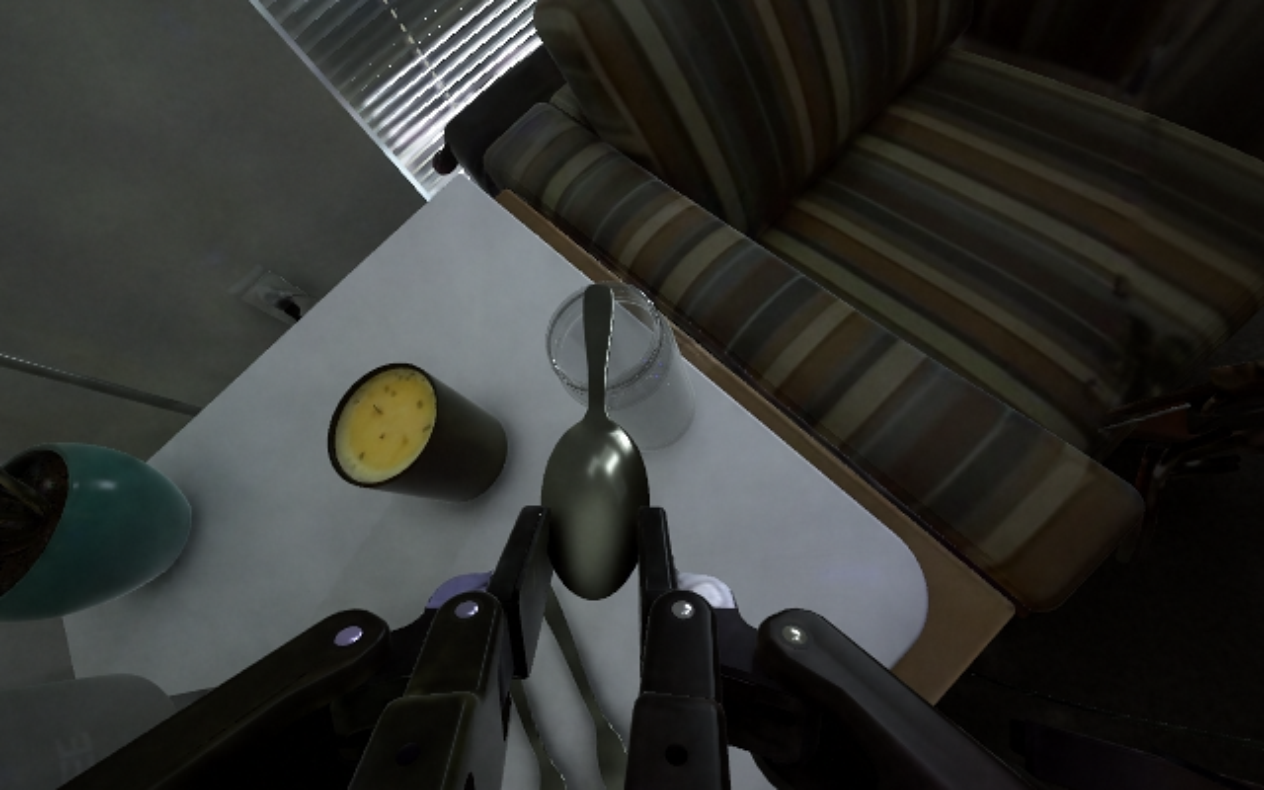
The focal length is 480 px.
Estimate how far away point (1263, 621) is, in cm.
74.9
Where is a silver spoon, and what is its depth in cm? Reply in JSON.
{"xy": [601, 553], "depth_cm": 12.4}
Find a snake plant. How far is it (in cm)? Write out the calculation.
Pixel: (91, 534)
Edges: (95, 444), (95, 606)
Size in pixels = 606 - 444 = 162 px
Real size ≈ 13.5 cm
Distance from the camera = focal length × real size / size in pixels = 480 × 13.5 / 162 = 40.0 cm
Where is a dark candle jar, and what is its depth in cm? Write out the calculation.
Pixel: (417, 451)
Edges: (408, 495), (430, 373)
Size in pixels = √((430 - 408)² + (495 - 373)²) = 124 px
Real size ≈ 8.8 cm
Distance from the camera = focal length × real size / size in pixels = 480 × 8.8 / 124 = 34.1 cm
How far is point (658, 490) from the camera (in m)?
0.368
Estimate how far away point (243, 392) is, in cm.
51.7
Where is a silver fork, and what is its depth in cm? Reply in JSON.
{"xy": [611, 739], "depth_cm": 30.8}
